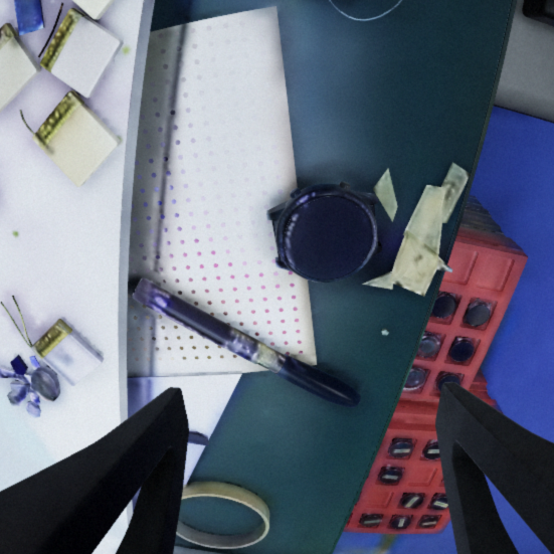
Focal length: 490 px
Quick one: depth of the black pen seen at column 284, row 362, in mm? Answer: 268 mm
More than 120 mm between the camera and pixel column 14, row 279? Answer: yes
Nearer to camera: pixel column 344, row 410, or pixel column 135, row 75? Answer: pixel column 135, row 75
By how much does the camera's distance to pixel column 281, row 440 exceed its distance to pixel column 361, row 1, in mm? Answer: 125 mm
